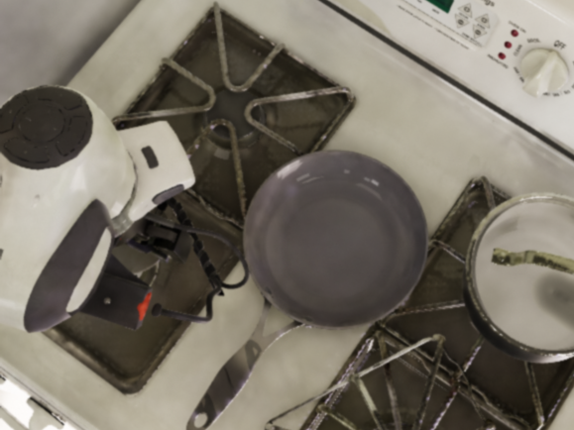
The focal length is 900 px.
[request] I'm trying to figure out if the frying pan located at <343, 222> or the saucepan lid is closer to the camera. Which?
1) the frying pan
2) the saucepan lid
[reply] 2
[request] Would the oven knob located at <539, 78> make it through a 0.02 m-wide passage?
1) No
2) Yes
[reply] 1
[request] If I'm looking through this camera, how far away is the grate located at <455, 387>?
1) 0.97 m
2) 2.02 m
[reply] 1
